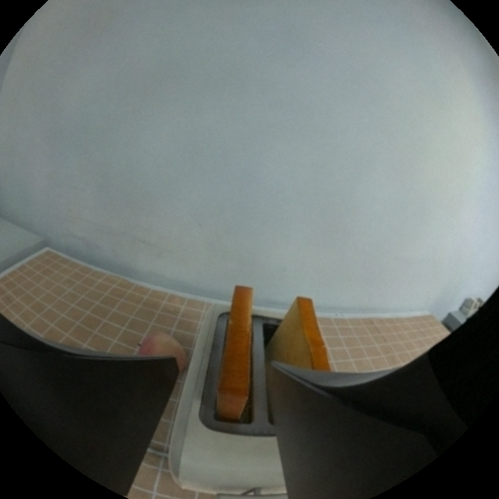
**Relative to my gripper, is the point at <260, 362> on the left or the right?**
Right

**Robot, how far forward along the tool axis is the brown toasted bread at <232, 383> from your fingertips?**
1.2cm

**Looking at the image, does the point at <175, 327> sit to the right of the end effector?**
Nope

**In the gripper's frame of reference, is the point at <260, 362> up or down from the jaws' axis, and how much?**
7.6cm down

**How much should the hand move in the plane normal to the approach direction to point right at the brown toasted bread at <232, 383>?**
0.3cm to the right, 3.0cm down

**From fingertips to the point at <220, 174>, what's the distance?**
38.3cm

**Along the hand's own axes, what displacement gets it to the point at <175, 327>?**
13.8cm to the left, 19.0cm down, 26.2cm forward

